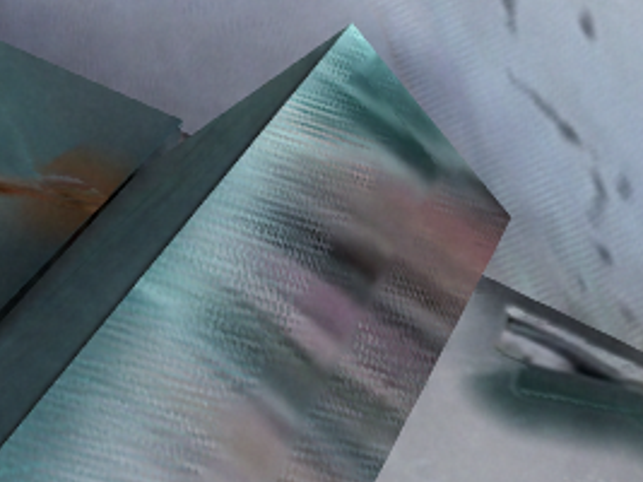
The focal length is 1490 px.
* **Euclidean distance the large streaky green block at [254, 379] to the spot at [97, 362] (cm):** 4.8
* **the spot at [97, 362] camera depth (cm):** 32.7
* **less depth (the spot at [63, 432] vs the large streaky green block at [254, 379]):** spot at [63, 432]
* **shallower of the spot at [208, 348] and the spot at [509, 275]:** spot at [208, 348]
* **the spot at [107, 259] distance from viewpoint (cm):** 40.7
